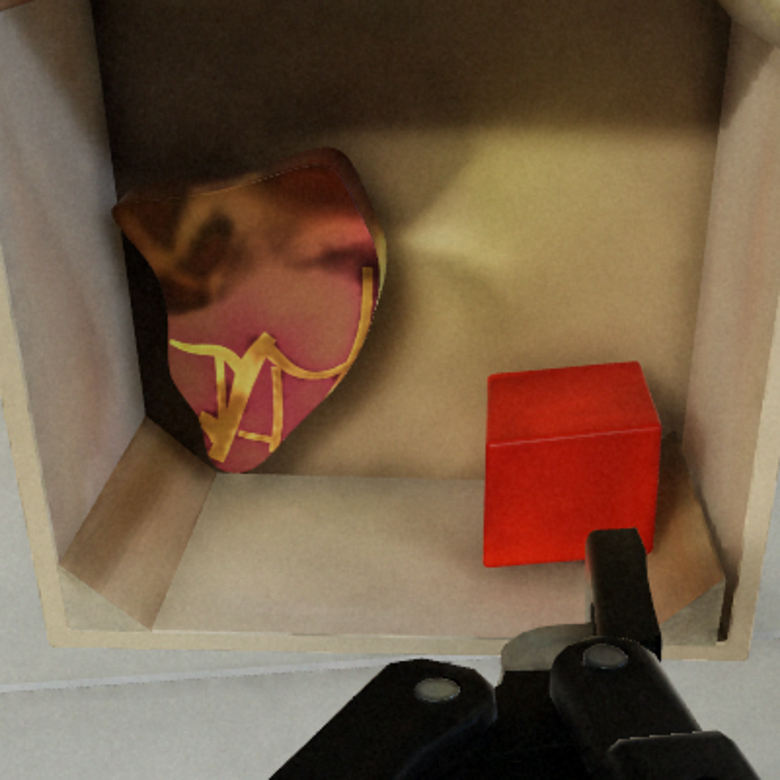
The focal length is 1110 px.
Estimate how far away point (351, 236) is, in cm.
22.1
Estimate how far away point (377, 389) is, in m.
0.250
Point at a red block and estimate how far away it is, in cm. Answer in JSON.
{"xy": [564, 474], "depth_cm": 21.8}
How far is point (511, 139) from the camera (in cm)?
22.5
